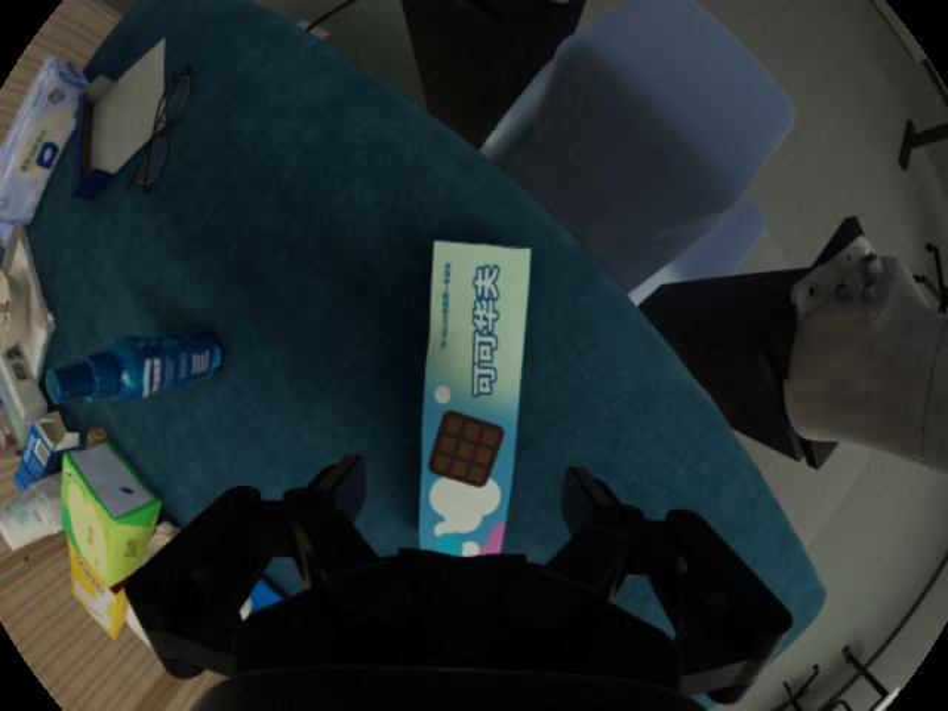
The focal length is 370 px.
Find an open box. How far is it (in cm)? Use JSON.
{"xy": [137, 101], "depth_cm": 22.0}
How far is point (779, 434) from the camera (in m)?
0.281
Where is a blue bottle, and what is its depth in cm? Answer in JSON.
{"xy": [187, 351], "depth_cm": 21.0}
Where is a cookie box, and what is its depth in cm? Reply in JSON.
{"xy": [485, 456], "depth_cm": 21.1}
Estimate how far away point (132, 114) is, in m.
0.222
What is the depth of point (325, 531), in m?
0.074
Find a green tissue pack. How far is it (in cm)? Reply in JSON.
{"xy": [95, 480], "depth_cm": 21.3}
